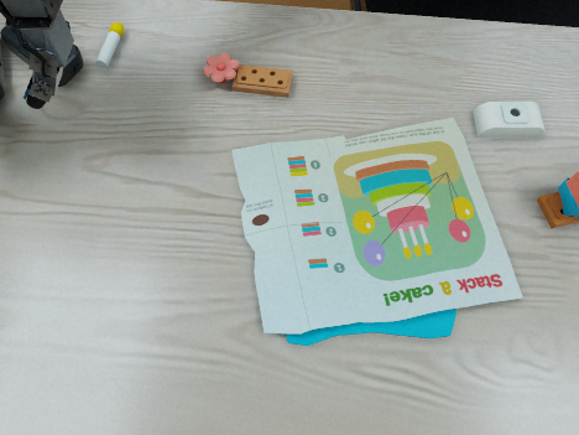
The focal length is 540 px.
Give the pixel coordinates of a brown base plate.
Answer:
(554, 215)

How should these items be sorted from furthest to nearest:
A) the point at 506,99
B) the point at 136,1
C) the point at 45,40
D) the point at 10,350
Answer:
the point at 136,1
the point at 506,99
the point at 10,350
the point at 45,40

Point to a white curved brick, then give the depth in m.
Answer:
(522, 124), 0.564 m

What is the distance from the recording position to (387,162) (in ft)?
1.828

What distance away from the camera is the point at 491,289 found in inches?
19.82

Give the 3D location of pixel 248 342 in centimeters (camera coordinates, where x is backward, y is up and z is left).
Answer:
(-48.1, -11.1, 3.8)

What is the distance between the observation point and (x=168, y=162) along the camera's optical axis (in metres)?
0.554

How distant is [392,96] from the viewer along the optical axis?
59.9 cm

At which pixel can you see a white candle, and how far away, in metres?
[110, 41], 0.601 metres

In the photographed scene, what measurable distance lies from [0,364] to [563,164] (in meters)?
0.576

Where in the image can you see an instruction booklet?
[427,210]

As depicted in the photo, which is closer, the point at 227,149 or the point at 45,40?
the point at 45,40

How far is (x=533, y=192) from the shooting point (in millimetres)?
555

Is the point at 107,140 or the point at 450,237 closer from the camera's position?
the point at 450,237

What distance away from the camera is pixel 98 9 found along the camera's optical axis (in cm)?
64.2

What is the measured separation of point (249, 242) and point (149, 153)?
15.0cm

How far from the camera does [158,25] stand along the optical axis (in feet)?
2.077

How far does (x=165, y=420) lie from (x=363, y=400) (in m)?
0.168

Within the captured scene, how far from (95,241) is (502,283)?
1.259 ft

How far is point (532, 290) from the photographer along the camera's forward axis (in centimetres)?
51.3

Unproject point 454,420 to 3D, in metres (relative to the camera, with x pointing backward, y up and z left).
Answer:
(-0.464, -0.166, -0.134)

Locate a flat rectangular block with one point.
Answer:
(265, 77)
